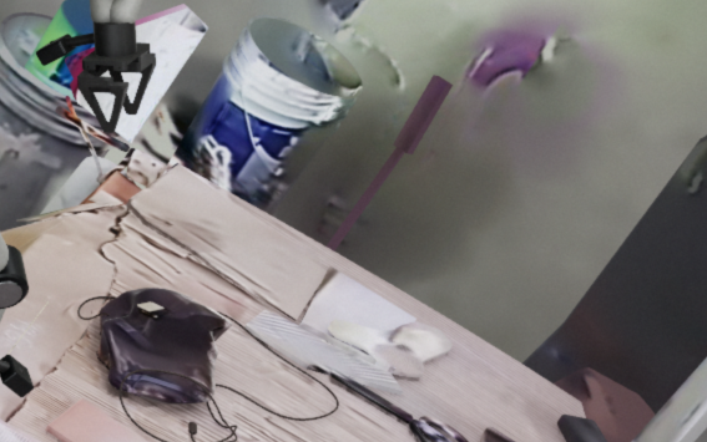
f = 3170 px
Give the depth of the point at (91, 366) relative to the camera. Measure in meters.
Approximately 4.47 m.
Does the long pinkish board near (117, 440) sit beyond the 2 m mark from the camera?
Yep.
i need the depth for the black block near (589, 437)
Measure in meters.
Approximately 5.00 m.
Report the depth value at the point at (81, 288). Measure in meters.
Approximately 4.65 m.
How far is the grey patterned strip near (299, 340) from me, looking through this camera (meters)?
Approximately 4.79 m.
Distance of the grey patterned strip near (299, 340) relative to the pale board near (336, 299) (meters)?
Approximately 0.18 m.
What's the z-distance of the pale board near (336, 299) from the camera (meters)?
Approximately 4.96 m.
